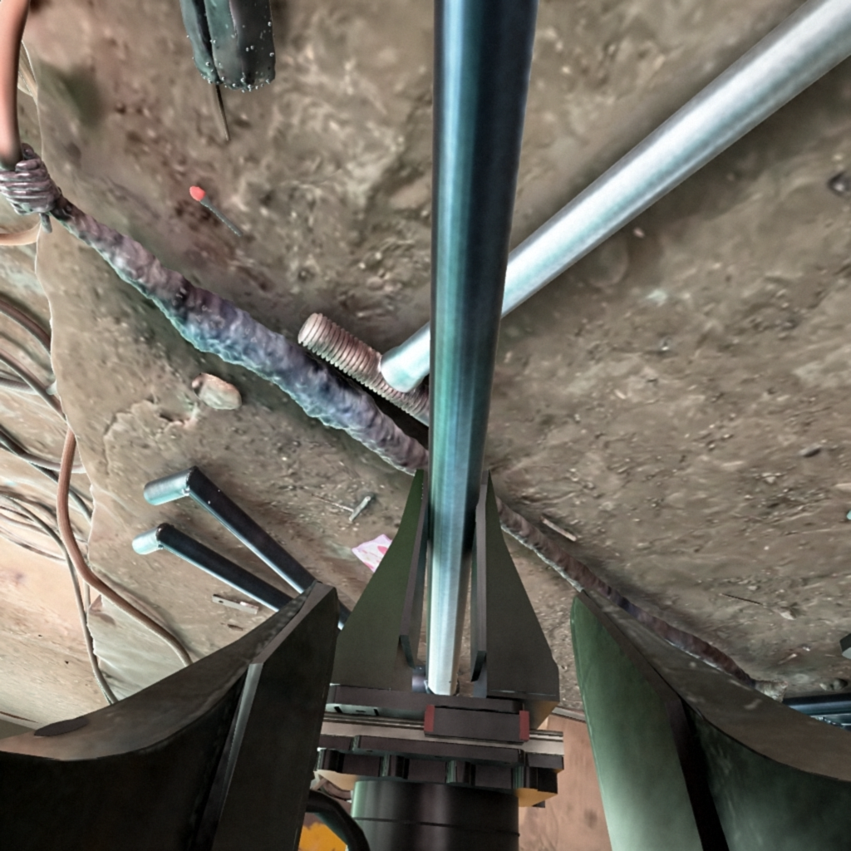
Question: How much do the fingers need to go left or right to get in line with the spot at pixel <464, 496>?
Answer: right 0.006 m

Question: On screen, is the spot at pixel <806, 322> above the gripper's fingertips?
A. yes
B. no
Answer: A

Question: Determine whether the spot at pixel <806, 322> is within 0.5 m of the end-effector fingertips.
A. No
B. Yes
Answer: B

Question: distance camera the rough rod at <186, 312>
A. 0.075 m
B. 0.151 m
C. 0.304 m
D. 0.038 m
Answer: C

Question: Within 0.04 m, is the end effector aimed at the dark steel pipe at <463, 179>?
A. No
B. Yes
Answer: A

